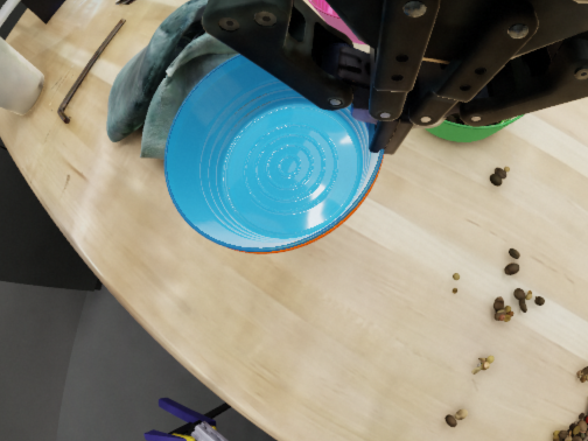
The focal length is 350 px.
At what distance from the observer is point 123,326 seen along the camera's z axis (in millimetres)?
1428

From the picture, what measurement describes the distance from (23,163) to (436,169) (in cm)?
54.5

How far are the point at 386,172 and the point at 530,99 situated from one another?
0.563 ft

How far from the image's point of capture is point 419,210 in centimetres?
25.0

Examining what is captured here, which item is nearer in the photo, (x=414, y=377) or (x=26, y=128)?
(x=414, y=377)

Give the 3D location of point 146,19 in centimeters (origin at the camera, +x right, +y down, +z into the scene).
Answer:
(-20.5, -26.8, 39.0)

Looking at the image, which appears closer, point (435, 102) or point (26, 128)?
point (435, 102)

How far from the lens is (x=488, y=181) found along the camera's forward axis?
238 millimetres

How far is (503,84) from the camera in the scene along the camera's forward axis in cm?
10.5

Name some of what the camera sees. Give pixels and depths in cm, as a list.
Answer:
- dark brown hex key (114, 32): 39.9 cm
- large white mug (12, 79): 37.2 cm

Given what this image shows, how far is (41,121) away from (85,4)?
0.795 ft

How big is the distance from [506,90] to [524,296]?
17.3cm

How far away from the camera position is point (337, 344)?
24.8 centimetres

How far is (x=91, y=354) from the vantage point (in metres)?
1.458

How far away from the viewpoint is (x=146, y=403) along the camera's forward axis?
1.321m

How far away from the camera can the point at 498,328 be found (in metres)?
0.216

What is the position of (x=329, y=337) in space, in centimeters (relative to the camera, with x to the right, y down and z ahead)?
(2.6, 8.8, 25.1)

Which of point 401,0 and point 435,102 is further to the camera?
point 435,102
